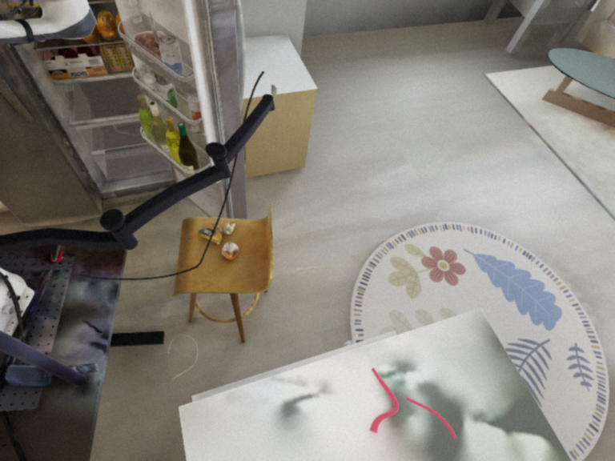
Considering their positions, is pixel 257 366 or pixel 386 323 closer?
pixel 257 366

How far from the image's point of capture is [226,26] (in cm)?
116.7

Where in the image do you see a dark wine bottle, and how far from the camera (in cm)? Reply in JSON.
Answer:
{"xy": [188, 155], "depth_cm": 153.9}

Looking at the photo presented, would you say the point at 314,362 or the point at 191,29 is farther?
the point at 191,29

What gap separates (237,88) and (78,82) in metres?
0.919

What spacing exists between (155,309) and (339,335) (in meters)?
0.987

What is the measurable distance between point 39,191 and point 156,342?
0.969 metres

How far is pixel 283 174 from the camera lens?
101.56 inches

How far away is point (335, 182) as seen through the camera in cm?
259.3

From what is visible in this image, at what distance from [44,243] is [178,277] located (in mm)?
822

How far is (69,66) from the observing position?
67.11 inches

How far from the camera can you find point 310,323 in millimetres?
2019

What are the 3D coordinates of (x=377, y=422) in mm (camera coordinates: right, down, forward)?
(177, 484, 936)

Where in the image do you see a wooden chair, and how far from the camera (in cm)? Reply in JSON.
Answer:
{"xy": [221, 274], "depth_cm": 147.9}

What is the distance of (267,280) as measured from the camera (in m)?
1.449

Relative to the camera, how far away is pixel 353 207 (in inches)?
97.97

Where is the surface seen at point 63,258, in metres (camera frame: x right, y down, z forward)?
(-0.778, 0.091, 1.184)

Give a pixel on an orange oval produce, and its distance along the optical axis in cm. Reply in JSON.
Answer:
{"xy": [107, 32], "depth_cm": 159.1}

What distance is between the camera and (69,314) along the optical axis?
1107 mm

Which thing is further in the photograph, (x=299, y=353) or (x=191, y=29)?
(x=299, y=353)
